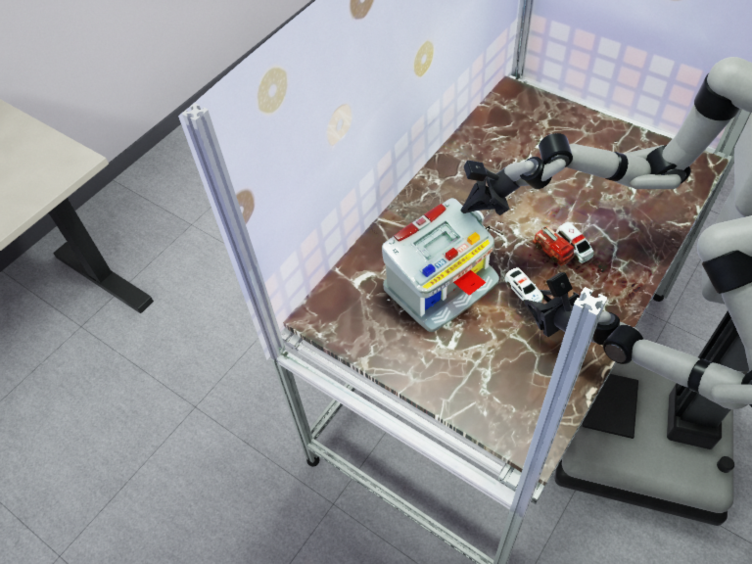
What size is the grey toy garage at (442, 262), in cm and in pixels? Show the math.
Physical size ≈ 27.7 cm
Edges: (394, 299), (486, 230)
Apparent size = √((486 − 394)² + (299 − 230)²) = 115 px
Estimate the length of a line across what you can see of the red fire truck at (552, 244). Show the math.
Physical size ≈ 10.8 cm
Edges: (537, 231), (570, 260)
Apparent size = √((570 − 537)² + (260 − 231)²) = 44 px
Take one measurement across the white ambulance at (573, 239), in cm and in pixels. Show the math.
Physical size ≈ 11.0 cm
Edges: (562, 224), (588, 259)
Apparent size = √((588 − 562)² + (259 − 224)²) = 44 px
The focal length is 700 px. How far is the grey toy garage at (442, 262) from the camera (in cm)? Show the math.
Distance from the camera = focal length × physical size ÷ apparent size = 700 × 27.7 ÷ 115 = 168.6 cm
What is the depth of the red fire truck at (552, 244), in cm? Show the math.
Distance from the camera = focal length × physical size ÷ apparent size = 700 × 10.8 ÷ 44 = 171.8 cm
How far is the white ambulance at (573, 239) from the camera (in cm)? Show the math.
Distance from the camera = focal length × physical size ÷ apparent size = 700 × 11.0 ÷ 44 = 175.0 cm
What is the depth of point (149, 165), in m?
3.125
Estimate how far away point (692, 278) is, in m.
2.607
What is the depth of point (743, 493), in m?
2.131
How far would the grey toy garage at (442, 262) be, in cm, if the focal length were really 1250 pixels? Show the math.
Distance from the camera = focal length × physical size ÷ apparent size = 1250 × 27.7 ÷ 115 = 301.1 cm
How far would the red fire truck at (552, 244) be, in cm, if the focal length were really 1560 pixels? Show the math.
Distance from the camera = focal length × physical size ÷ apparent size = 1560 × 10.8 ÷ 44 = 382.9 cm
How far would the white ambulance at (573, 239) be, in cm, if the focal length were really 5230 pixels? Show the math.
Distance from the camera = focal length × physical size ÷ apparent size = 5230 × 11.0 ÷ 44 = 1307.5 cm
